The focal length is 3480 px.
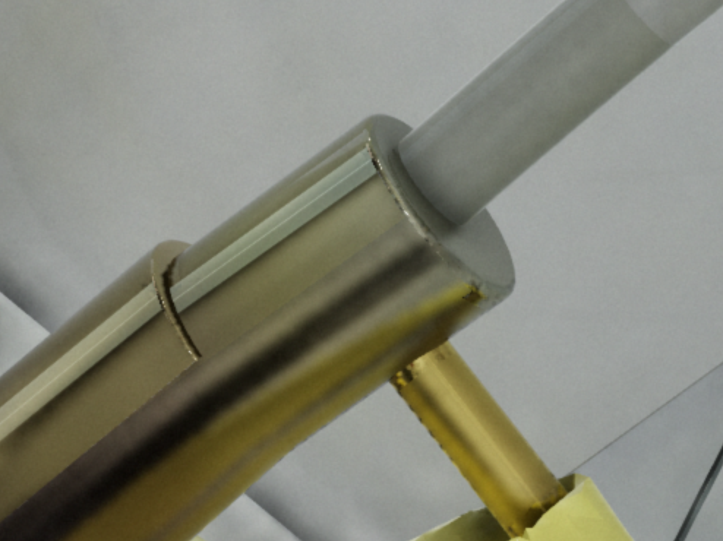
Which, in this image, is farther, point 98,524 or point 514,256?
point 514,256

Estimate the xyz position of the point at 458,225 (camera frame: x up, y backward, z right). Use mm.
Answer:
(5, -414, 12)

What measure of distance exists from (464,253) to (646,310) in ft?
1.381

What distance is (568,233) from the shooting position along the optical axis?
81.2cm

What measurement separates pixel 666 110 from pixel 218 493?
388 mm

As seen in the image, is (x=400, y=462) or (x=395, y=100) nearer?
(x=395, y=100)

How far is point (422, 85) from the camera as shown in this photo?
785mm

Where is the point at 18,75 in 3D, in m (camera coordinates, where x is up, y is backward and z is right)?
(0.043, -0.773, -0.076)

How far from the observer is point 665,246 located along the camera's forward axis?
817mm

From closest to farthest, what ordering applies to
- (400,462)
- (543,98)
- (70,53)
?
1. (543,98)
2. (70,53)
3. (400,462)

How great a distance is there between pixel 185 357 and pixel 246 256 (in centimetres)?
1.4

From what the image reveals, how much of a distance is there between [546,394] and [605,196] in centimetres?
5.7

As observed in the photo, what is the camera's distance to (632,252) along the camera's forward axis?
0.817m

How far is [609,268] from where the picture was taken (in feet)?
2.686

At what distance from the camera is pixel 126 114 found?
781mm

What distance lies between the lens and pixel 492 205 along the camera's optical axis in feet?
2.642

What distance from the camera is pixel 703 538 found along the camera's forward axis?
80.2cm
